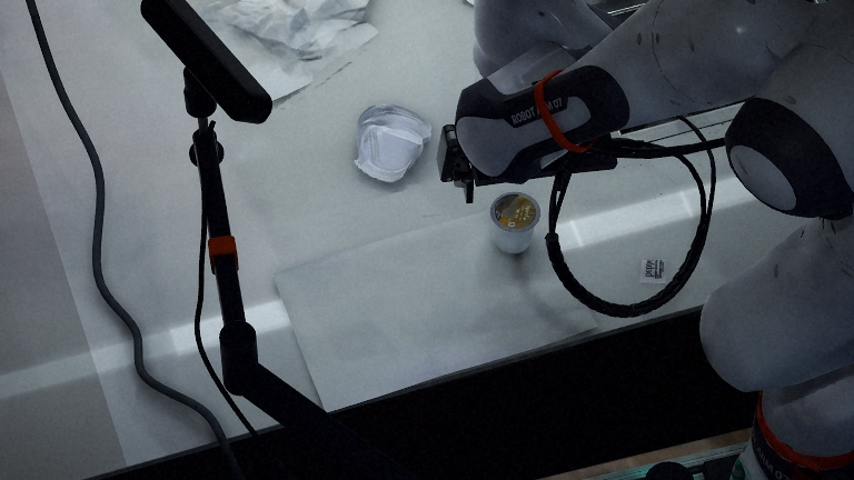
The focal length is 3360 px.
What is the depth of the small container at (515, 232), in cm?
336.0
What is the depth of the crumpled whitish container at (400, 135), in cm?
355.2
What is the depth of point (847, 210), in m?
2.669
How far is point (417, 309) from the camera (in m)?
3.308
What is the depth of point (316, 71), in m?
3.477
